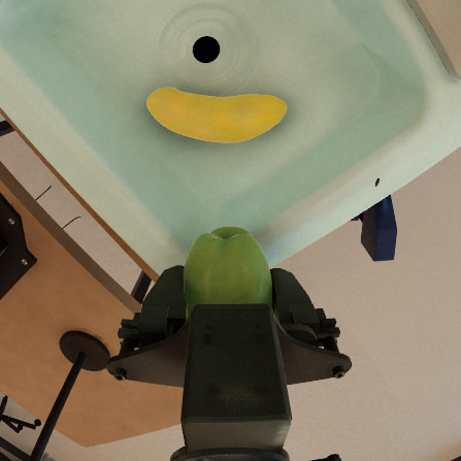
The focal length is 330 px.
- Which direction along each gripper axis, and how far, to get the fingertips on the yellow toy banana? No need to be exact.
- Approximately 0 inches right, 3 inches up and 2 inches forward.
